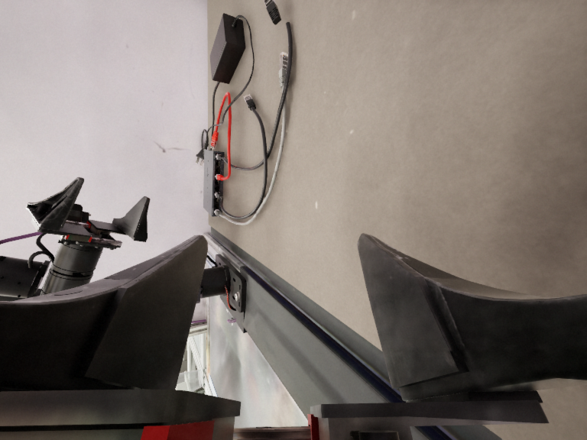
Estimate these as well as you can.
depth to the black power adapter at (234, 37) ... 45.8 cm
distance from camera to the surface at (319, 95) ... 28.7 cm
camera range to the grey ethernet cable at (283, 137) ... 35.4 cm
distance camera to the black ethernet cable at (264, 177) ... 39.5 cm
